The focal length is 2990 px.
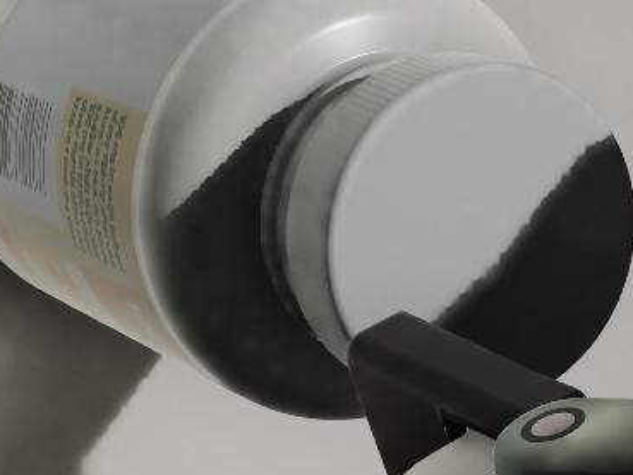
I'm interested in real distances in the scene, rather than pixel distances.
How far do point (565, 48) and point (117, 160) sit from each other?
12.1 centimetres

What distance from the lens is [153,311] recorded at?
363 mm

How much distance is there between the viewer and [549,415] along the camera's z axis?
0.850 ft

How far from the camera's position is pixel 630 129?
0.472 metres

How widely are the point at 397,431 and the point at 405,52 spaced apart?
0.253 ft

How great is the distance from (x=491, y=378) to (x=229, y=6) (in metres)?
0.096

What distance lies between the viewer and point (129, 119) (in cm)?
36.1

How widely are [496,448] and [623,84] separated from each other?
0.714 ft

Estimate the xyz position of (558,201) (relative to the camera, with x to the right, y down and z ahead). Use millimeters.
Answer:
(28, -4, 344)

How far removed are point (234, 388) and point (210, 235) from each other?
2.2cm

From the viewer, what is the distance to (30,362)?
1.416 feet

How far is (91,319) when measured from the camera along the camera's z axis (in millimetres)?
435

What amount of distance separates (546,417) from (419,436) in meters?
0.032

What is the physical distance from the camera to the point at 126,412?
440 mm

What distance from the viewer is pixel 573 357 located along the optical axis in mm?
348

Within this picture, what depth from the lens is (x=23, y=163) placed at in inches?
15.33

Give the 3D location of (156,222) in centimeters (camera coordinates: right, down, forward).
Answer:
(-1.9, -0.2, 35.4)

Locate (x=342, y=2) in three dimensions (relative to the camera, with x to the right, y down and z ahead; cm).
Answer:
(0.3, -2.8, 35.6)
